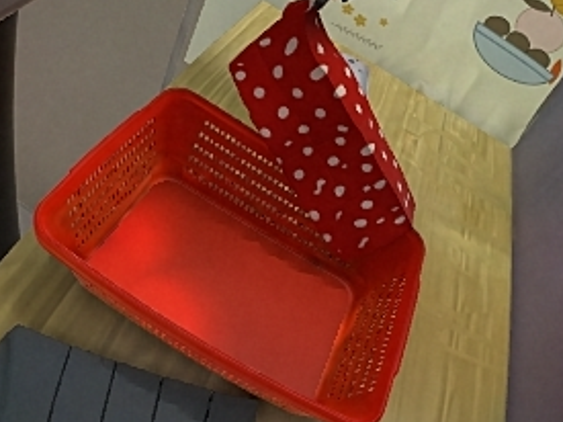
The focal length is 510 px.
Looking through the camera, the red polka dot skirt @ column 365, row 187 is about 21 inches away.
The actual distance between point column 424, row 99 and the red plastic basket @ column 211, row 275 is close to 24 inches.
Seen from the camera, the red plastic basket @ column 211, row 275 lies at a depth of 22 inches.
